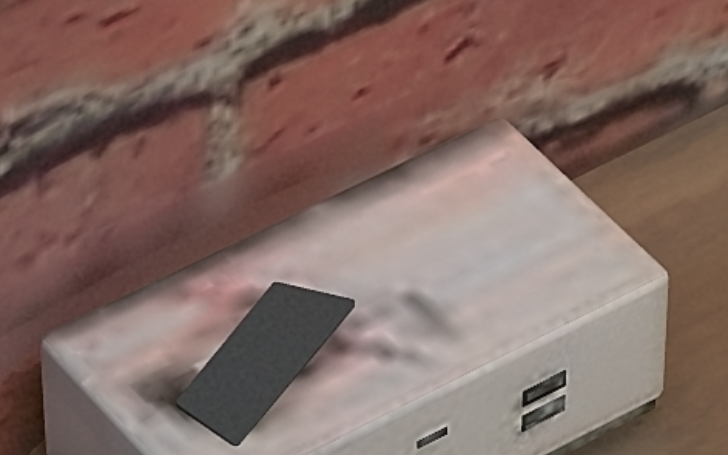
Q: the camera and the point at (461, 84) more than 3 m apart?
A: nope
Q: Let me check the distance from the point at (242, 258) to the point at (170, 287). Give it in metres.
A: 0.02 m
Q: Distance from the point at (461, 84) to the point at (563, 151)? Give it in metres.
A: 0.05 m
